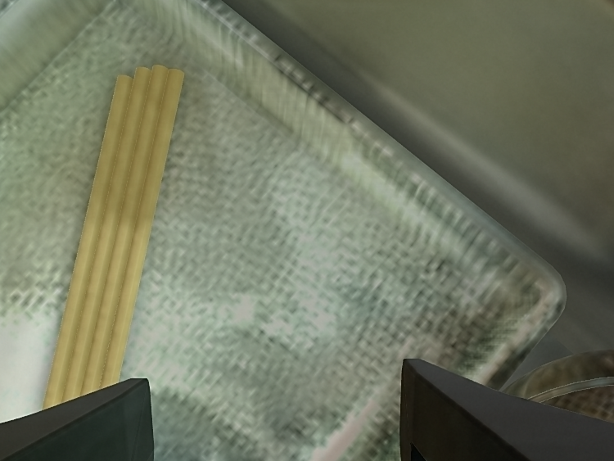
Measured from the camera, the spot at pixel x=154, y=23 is 348 millimetres away.
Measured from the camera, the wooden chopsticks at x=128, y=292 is 316 millimetres away.
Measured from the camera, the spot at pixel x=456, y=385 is 100 millimetres away.
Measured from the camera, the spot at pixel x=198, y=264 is 325 millimetres away.
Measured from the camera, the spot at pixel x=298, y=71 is 305 millimetres away.
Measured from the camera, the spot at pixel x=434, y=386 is 99 millimetres away.
